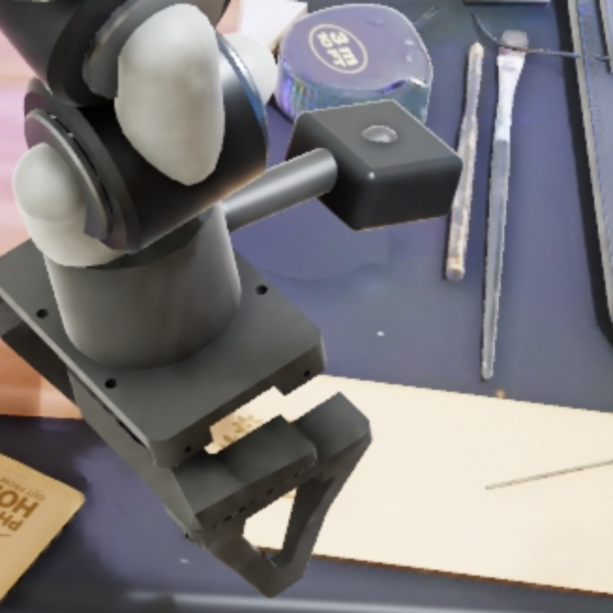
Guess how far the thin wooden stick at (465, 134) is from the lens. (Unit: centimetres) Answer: 138 centimetres.
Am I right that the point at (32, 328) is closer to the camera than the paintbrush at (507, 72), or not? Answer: Yes.
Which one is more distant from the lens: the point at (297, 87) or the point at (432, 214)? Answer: The point at (297, 87).
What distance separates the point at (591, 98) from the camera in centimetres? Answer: 138 centimetres.
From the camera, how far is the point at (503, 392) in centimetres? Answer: 128 centimetres.
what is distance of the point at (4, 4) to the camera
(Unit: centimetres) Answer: 94 centimetres.
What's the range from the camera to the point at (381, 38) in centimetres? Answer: 139 centimetres.
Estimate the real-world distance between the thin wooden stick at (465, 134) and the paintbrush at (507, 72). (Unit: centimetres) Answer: 5 centimetres.
